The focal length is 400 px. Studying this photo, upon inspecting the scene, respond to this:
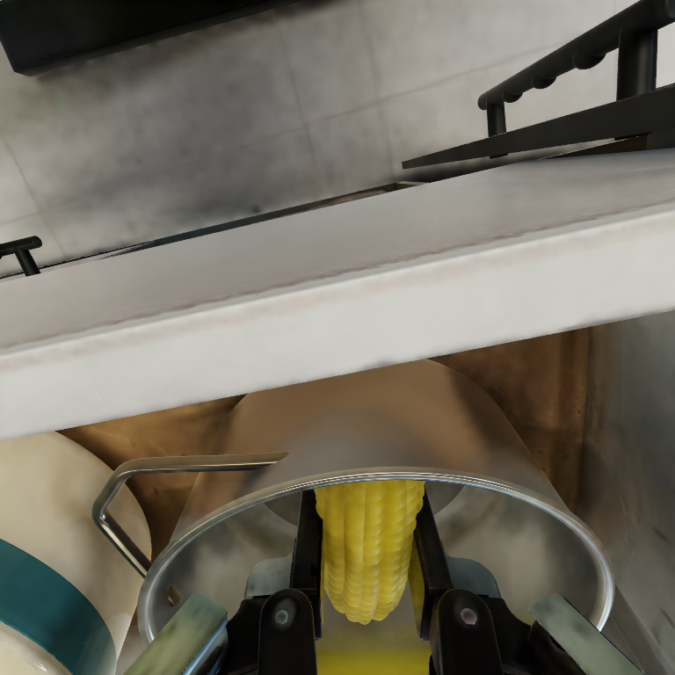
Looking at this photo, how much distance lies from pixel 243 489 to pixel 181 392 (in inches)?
1.65

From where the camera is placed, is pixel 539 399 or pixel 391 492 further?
pixel 539 399

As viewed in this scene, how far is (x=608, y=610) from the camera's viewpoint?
0.102 metres

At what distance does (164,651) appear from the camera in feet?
0.260

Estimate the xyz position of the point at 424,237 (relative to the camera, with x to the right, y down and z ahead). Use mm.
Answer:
(13, -15, 60)

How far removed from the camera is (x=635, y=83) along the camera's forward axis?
0.165m

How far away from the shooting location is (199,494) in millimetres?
99

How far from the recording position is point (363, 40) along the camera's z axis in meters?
0.504

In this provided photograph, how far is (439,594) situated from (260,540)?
3.66 inches

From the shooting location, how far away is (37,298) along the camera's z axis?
0.099 metres

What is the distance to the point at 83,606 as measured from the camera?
4.34 inches

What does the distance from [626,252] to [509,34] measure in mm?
612

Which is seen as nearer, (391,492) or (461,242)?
(461,242)

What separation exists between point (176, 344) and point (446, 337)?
33 mm

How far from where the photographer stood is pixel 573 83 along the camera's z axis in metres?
0.519

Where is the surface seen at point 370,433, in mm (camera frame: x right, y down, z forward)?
(7, 21, 89)

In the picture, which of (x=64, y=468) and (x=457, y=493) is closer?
(x=64, y=468)
